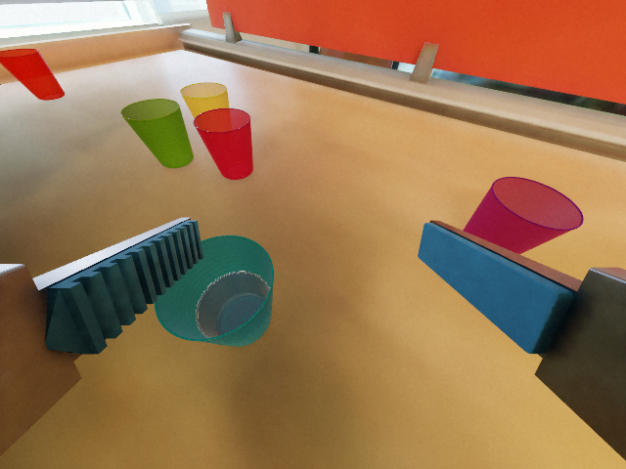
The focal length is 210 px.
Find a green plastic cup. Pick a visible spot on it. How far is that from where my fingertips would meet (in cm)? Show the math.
Where the fingertips would meet: pixel (311, 239), depth ≈ 8.6 cm
Green plastic cup: pixel (172, 143), depth ≈ 31.2 cm
Ahead = object depth - fingertip depth = 31.2 - 8.6 = 22.6 cm
Right of the fingertips ≈ -21.1 cm
Down from the fingertips ≈ -13.9 cm
Straight-line distance = √(ahead² + right² + down²) = √(22.6² + (-21.1)² + (-13.9)²) = 33.9 cm
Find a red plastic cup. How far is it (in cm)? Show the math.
Pixel: (42, 87)
Opposite edges: (21, 83), (44, 60)
Size in the image = √((44 - 21)² + (83 - 60)²) = 33 px
True size ≈ 7.2 cm
Distance = focal length · true size / size in the image = 210 · 7.2 / 33 = 45.8 cm
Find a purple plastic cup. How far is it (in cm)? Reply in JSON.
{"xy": [509, 199], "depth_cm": 24.0}
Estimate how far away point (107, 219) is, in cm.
27.5
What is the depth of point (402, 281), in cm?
23.3
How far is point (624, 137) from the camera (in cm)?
40.4
